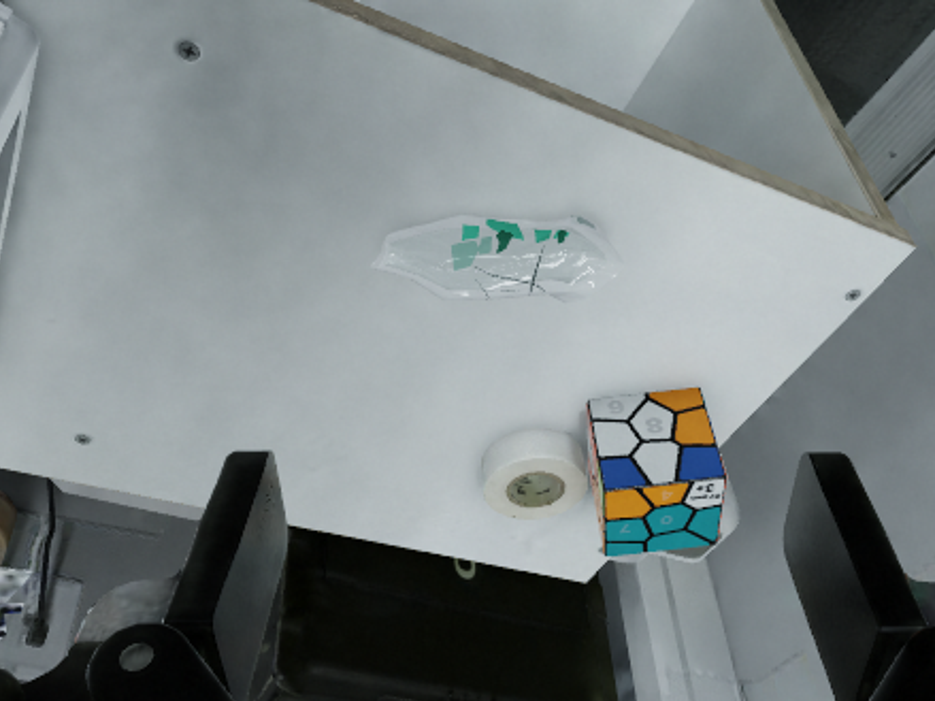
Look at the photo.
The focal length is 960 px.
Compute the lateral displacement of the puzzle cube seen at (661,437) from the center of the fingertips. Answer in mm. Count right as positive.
+70

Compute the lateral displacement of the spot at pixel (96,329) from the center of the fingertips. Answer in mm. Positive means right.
-183

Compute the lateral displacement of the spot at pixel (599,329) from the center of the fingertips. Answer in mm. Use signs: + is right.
+39

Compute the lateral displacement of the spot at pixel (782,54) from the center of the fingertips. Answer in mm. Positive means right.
+149

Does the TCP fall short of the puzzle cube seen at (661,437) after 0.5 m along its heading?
No

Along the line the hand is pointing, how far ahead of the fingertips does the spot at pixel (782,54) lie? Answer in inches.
15.9

